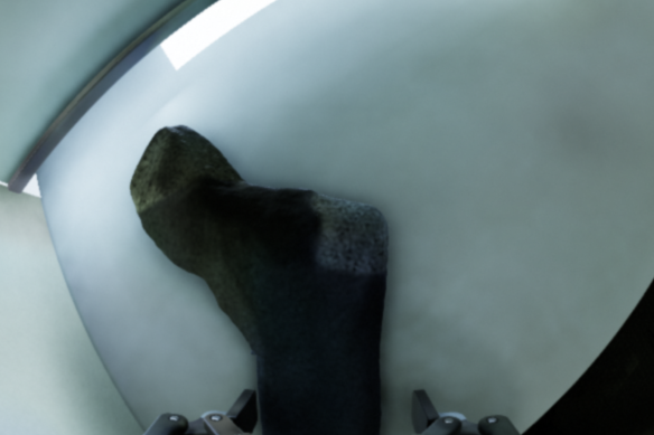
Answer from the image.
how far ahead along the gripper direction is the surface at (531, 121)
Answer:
0.5 centimeters
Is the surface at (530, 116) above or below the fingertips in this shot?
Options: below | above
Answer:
above
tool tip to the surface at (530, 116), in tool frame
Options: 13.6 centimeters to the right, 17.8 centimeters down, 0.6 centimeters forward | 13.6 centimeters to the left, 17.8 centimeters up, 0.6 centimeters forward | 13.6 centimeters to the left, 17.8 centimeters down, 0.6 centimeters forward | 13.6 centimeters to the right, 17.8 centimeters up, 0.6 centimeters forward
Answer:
13.6 centimeters to the right, 17.8 centimeters up, 0.6 centimeters forward
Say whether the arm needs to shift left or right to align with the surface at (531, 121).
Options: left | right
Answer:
right
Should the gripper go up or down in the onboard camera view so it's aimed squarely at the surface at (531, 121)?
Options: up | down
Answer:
up
